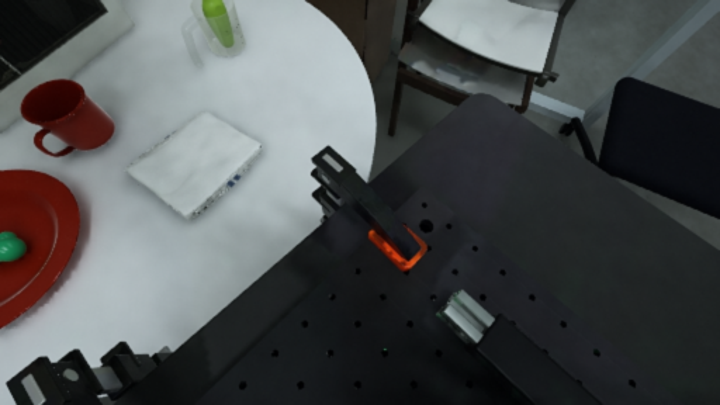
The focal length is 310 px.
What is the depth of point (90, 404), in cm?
17.0
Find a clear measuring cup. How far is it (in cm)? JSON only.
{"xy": [228, 35], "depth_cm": 59.6}
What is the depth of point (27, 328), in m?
0.41
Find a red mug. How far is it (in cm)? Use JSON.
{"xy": [68, 104], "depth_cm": 52.1}
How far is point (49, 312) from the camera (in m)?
0.42
